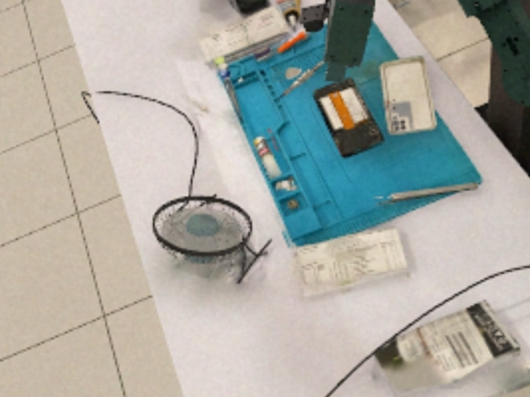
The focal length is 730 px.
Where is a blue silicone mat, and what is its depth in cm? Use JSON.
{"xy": [310, 161], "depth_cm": 121.3}
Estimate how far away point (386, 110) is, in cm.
123.2
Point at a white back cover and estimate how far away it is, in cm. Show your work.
Pixel: (405, 78)
Opposite edges: (383, 99), (430, 91)
Span in pixels = √((430 − 383)² + (99 − 91)²) = 48 px
True span ≈ 7.9 cm
Distance = focal length × true span ÷ span in pixels = 730 × 7.9 ÷ 48 = 120.1 cm
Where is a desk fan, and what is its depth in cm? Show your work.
Pixel: (201, 227)
Opposite edges: (157, 209), (261, 254)
Span in pixels = √((261 − 157)² + (254 − 209)²) = 113 px
True span ≈ 17.7 cm
Distance = focal length × true span ÷ span in pixels = 730 × 17.7 ÷ 113 = 114.3 cm
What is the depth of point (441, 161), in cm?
115.3
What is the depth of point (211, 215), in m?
1.125
